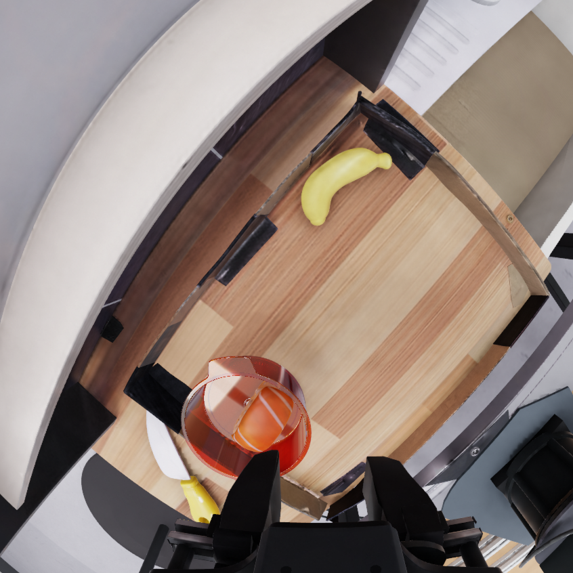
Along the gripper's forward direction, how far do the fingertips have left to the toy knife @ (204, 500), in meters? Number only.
0.095
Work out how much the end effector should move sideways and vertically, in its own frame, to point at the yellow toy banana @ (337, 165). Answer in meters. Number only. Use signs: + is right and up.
(0.008, 0.144)
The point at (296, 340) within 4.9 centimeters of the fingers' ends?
No
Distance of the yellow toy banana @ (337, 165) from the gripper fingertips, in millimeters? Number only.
167
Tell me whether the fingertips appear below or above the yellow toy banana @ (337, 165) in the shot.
Below
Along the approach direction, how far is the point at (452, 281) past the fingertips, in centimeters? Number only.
11.1
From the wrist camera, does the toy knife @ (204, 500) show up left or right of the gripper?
left
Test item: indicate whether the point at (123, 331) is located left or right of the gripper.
left
